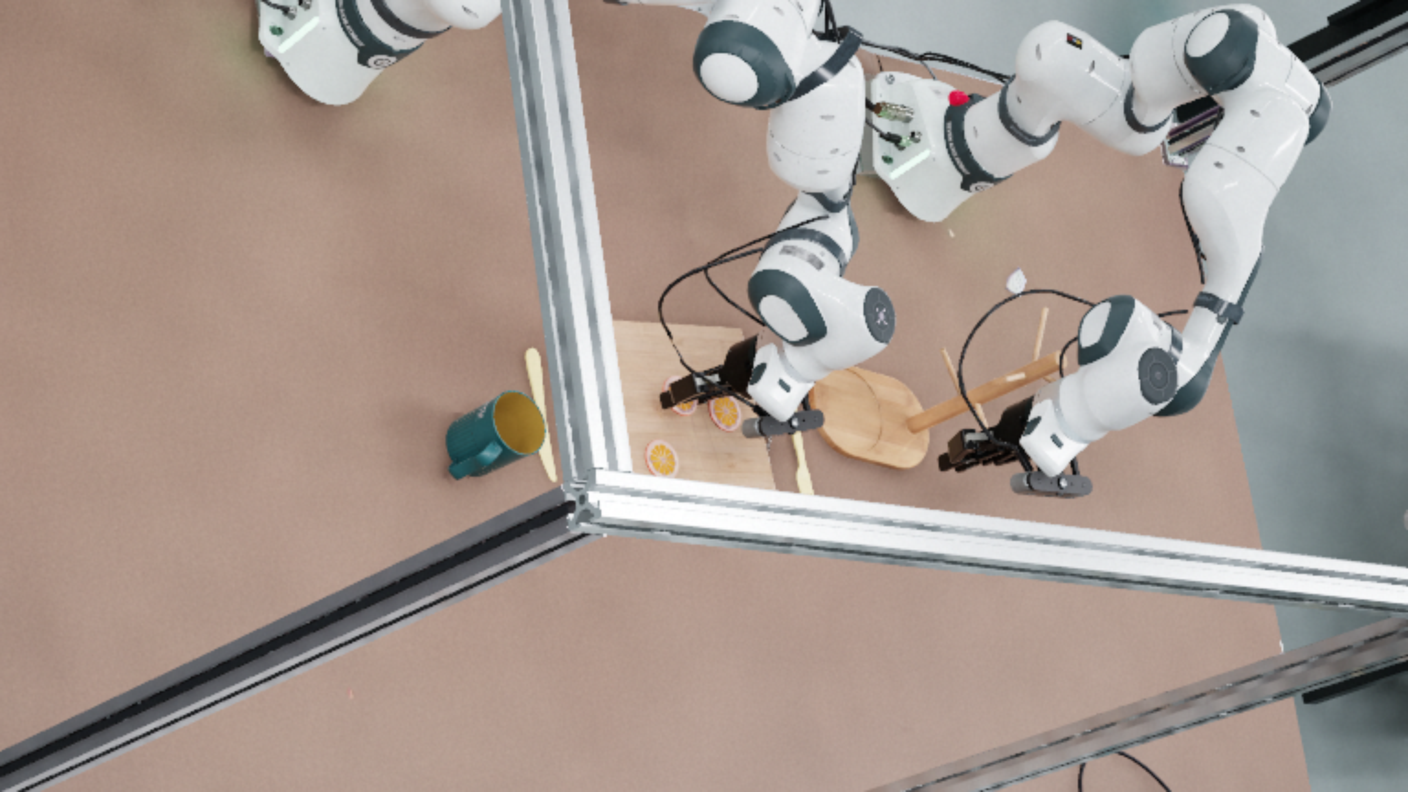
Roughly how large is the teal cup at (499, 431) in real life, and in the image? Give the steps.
Physical span ≈ 12.2 cm
Endpoints: (449, 453), (542, 413)
Span in the image = √((542 - 449)² + (453 - 413)²) = 101 px
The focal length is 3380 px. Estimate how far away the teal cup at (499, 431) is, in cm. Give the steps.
Distance from the camera = focal length × physical span / span in the image = 3380 × 12.2 / 101 = 408.3 cm
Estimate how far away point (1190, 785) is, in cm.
483.6
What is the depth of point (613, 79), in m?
4.498
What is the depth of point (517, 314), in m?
4.237
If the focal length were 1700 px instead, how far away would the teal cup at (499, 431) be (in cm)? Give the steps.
Distance from the camera = focal length × physical span / span in the image = 1700 × 12.2 / 101 = 205.3 cm
